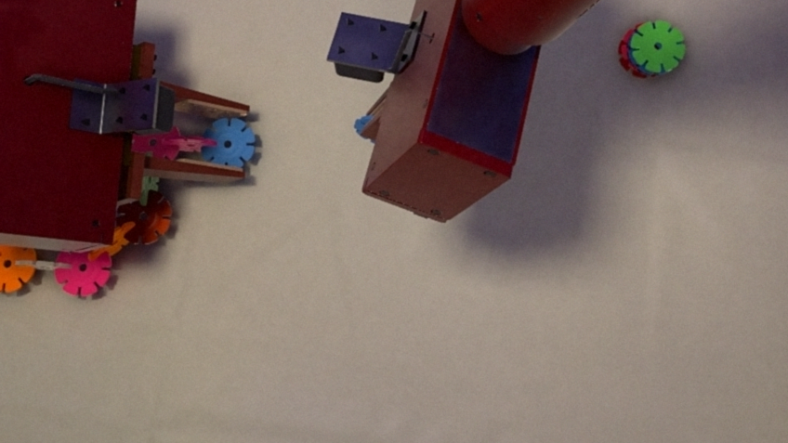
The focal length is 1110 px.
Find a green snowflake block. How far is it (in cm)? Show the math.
Position in the image: (646, 30)
Opposite edges: (655, 21), (660, 71)
Span in pixels = √((660 − 655)² + (71 − 21)²) = 50 px
Real span ≈ 3.2 cm
Depth = focal length × real span / span in pixels = 1110 × 3.2 / 50 = 71.0 cm
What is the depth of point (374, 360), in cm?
64.2
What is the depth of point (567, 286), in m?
0.650
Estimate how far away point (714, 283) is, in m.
0.648
